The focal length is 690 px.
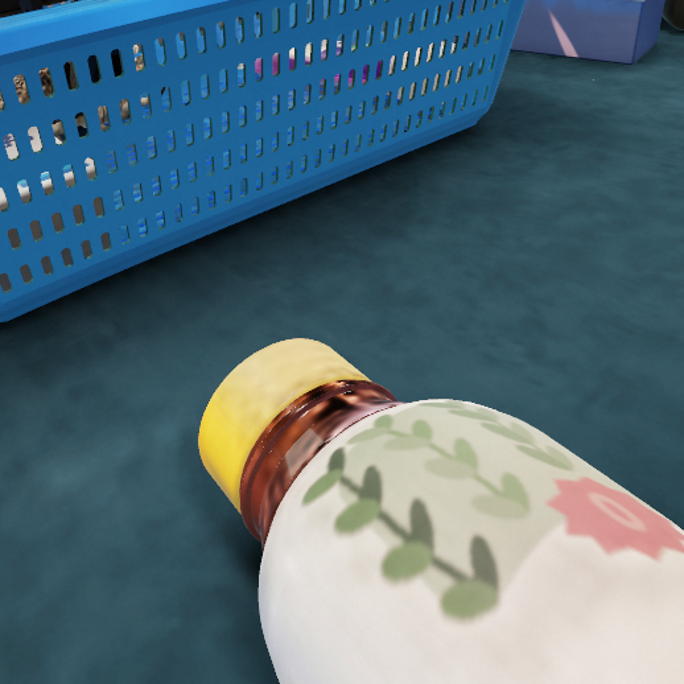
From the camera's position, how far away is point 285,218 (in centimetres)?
30.1

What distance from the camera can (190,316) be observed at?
0.247m

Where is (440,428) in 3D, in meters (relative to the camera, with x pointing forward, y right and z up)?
(0.110, 0.015, -0.013)

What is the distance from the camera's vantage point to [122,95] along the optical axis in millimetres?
216

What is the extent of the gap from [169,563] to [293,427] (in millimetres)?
61

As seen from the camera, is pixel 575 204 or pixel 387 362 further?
pixel 575 204

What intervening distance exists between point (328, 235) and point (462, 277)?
0.063m

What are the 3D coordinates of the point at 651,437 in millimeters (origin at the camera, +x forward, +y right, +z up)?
(190, 82, -25)

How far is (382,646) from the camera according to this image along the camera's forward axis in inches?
3.63

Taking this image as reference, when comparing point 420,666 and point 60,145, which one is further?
point 60,145

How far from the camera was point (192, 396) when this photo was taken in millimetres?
213

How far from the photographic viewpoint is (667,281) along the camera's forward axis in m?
0.245

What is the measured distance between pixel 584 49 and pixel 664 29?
0.298 ft

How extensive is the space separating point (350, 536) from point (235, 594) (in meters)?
0.071

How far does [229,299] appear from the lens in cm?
25.4

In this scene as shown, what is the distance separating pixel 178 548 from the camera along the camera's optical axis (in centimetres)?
17.0
